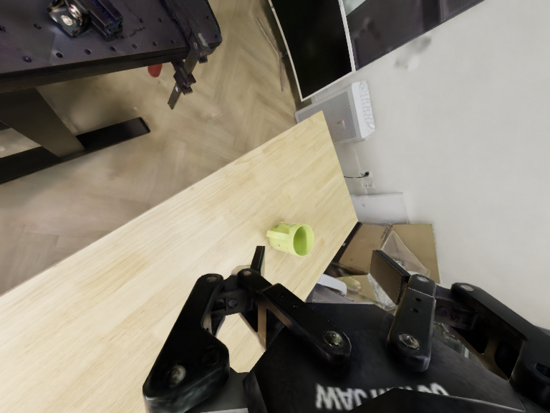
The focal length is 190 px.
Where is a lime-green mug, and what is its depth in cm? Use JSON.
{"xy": [301, 244], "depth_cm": 54.0}
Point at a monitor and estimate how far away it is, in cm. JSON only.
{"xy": [322, 40], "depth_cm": 117.7}
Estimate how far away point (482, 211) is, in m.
1.34
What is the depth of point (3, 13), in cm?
20.4
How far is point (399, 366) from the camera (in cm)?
6.1
